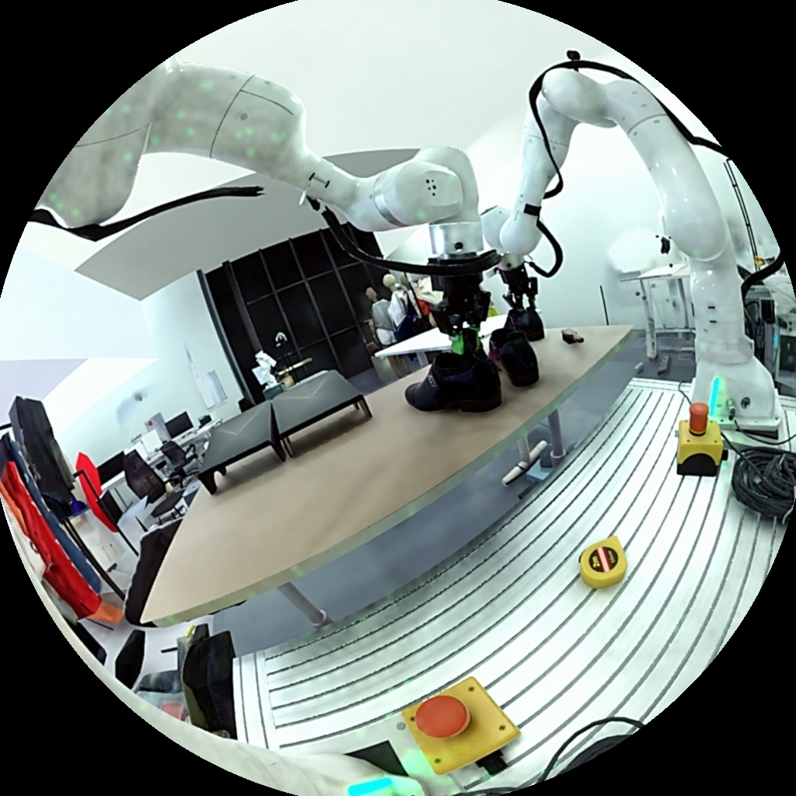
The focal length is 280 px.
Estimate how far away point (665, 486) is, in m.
0.274
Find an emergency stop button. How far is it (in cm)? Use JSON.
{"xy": [457, 709], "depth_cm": 10.6}
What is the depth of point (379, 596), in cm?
109.2
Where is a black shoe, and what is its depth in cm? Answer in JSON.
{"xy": [482, 392], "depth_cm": 45.3}
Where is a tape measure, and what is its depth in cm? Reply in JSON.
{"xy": [595, 570], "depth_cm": 22.1}
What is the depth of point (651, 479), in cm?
30.4
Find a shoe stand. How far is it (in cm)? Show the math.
Location: (300, 399)
Edge pixels: (278, 429), (357, 390)
Span in pixels = √((357 - 278)² + (429 - 390)²) = 88 px
Physical span ≈ 21.2 cm
Depth = focal length × physical span / span in pixels = 280 × 21.2 / 88 = 67.5 cm
